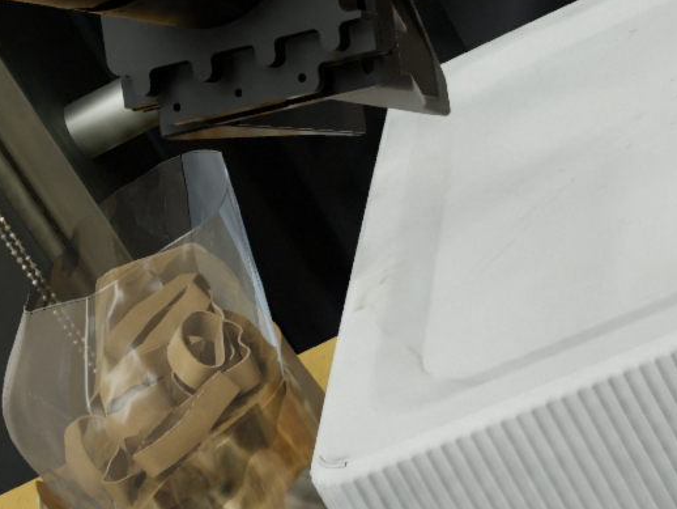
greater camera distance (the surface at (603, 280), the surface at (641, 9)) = the surface at (641, 9)
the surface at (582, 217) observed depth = 35 inches
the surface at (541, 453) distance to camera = 31 inches
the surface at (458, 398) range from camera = 32 inches
